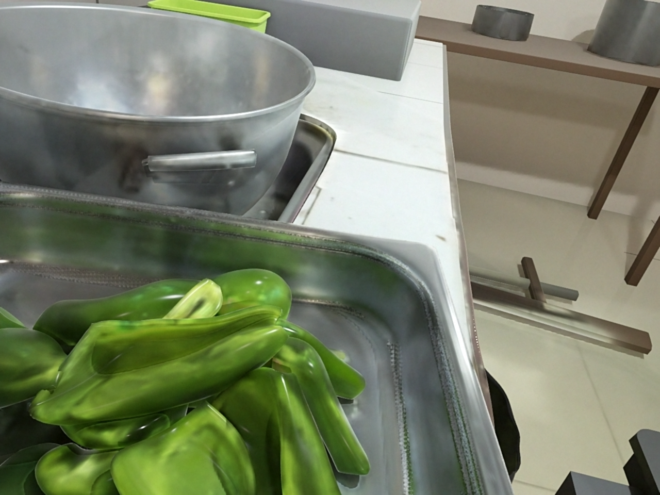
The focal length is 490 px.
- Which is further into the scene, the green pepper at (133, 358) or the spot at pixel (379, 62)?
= spot at pixel (379, 62)
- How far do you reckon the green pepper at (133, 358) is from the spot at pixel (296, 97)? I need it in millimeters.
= 309
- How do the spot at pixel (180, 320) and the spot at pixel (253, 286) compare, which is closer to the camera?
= spot at pixel (180, 320)
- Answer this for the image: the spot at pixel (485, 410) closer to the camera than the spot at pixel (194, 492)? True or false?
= False.
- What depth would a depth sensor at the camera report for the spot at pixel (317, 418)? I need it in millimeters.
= 239
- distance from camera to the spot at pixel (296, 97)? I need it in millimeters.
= 475
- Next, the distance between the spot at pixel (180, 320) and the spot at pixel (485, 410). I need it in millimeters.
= 149
